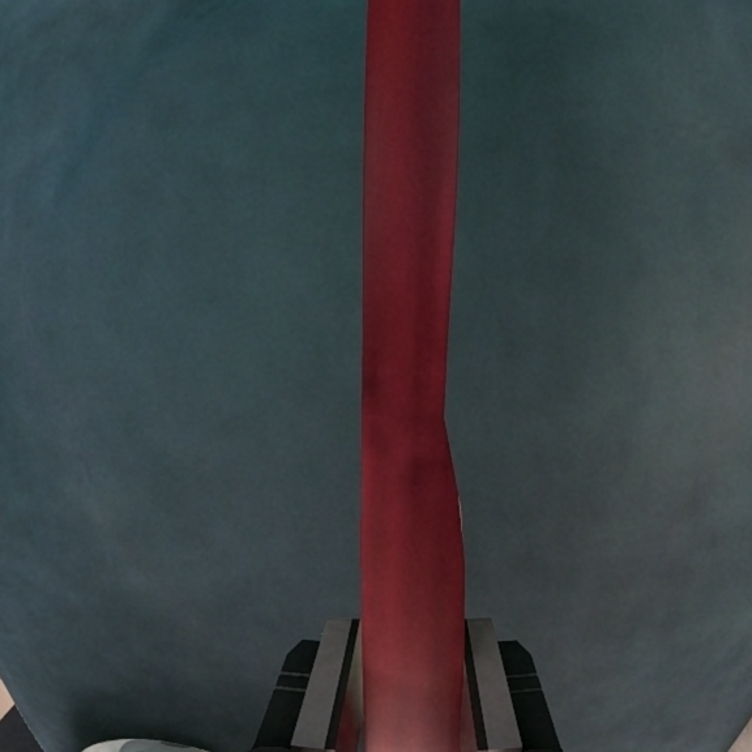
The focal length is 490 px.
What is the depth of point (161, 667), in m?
0.172
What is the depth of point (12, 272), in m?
0.145
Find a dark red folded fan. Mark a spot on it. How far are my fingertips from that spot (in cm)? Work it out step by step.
Where the fingertips would meet: pixel (408, 672), depth ~ 8.8 cm
Dark red folded fan: pixel (410, 263), depth ~ 6.5 cm
Ahead = object depth - fingertip depth = 6.5 - 8.8 = -2.3 cm
Right of the fingertips ~ 0.1 cm
Down from the fingertips ~ -7.5 cm
Distance = sqrt(ahead**2 + right**2 + down**2) = sqrt((-2.3)**2 + 0.1**2 + (-7.5)**2) = 7.8 cm
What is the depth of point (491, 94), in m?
0.136
